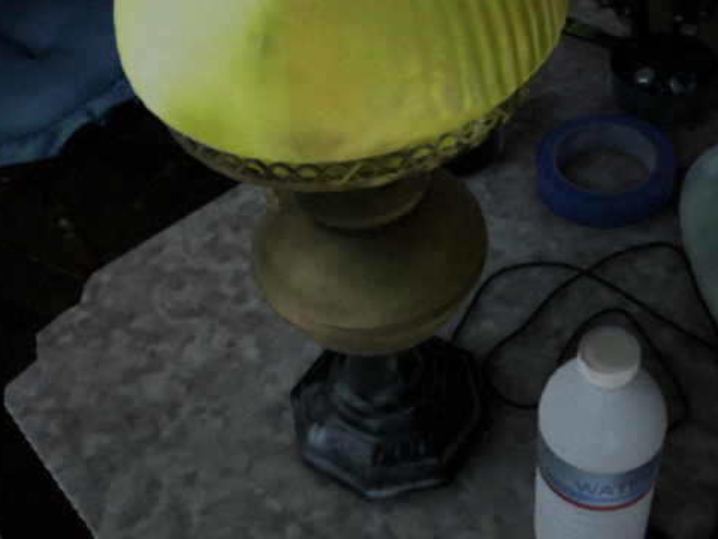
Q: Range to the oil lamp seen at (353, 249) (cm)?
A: 55.6 cm
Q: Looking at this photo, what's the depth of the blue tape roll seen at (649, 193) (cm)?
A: 80.9 cm
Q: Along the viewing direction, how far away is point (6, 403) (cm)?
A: 77.3 cm
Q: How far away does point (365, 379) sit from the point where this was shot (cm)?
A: 67.3 cm
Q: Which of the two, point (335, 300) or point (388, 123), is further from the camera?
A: Point (335, 300)
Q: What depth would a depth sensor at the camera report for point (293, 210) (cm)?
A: 58.0 cm
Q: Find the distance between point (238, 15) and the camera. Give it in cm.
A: 40.1 cm
